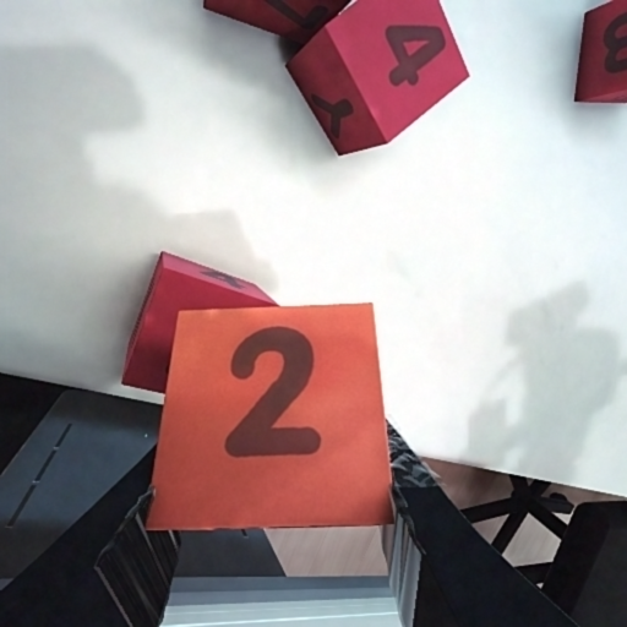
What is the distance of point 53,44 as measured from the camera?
15.7cm

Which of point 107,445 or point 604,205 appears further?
point 107,445

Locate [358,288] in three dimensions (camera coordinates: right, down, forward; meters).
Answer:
(0.027, -0.015, 0.235)

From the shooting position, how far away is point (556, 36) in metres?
0.240

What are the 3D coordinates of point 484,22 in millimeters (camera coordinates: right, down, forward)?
(96, -163, 221)

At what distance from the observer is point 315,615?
305mm

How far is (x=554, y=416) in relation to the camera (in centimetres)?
33.6

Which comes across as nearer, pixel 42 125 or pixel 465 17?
pixel 42 125

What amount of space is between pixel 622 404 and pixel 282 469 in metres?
0.415

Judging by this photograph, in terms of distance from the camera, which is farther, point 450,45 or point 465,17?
point 465,17

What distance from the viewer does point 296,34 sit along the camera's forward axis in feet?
0.595

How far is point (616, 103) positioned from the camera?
0.889ft

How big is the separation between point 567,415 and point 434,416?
146mm

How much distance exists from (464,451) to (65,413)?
655mm

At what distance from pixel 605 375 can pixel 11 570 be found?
58.5 cm

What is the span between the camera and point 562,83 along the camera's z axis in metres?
0.251

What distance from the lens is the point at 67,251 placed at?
0.580 feet
